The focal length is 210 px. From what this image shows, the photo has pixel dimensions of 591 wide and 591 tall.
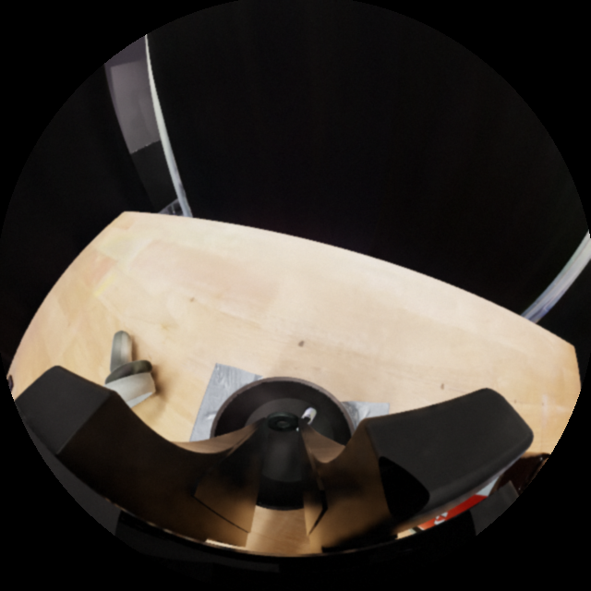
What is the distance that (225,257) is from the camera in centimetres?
26.8

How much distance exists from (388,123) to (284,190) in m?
0.327

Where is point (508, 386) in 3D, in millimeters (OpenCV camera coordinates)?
(263, 112, 140)

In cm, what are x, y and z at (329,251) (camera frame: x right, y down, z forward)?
(4.5, -5.8, 27.0)

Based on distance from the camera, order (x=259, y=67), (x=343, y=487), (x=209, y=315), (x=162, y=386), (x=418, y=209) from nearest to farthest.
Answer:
1. (x=343, y=487)
2. (x=162, y=386)
3. (x=209, y=315)
4. (x=259, y=67)
5. (x=418, y=209)

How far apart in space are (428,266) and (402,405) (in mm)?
495

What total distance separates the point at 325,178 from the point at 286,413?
463mm

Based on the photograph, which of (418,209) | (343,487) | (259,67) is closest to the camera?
(343,487)

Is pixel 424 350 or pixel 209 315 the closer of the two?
pixel 424 350

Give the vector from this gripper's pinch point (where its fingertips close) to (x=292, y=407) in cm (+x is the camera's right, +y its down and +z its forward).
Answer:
(0.6, 1.5, 4.4)

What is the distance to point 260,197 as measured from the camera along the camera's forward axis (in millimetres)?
565

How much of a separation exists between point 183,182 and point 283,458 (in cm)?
80.2

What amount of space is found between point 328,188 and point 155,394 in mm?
494

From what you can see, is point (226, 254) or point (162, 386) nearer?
point (162, 386)

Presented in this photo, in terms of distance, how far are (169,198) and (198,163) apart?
115.2 cm

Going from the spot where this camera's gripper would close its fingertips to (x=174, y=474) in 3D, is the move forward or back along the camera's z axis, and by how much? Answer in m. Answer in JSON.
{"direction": "back", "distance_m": 0.088}

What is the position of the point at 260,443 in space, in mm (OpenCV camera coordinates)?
(-17, 74, 84)

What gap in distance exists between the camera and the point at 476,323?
0.643 ft

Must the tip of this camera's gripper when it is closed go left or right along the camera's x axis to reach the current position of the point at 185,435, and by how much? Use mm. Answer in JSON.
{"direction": "left", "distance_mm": 90}

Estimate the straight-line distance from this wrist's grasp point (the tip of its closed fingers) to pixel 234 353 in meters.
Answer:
0.095

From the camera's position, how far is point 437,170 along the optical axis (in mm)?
321

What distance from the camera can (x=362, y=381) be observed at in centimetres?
16.9

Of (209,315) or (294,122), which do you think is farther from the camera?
(294,122)

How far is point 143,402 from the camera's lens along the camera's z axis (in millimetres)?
151

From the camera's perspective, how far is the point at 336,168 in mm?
386

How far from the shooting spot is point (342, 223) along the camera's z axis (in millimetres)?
494

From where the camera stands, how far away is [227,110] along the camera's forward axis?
0.356 metres
